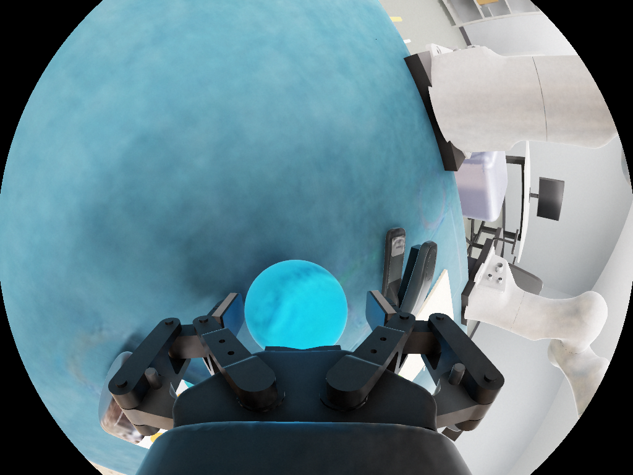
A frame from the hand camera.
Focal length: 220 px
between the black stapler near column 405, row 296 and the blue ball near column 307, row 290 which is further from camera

The black stapler

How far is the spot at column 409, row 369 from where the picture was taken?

0.356 m

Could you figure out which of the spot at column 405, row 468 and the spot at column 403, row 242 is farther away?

The spot at column 403, row 242

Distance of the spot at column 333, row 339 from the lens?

0.117 m

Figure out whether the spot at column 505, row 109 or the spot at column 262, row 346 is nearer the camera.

The spot at column 262, row 346

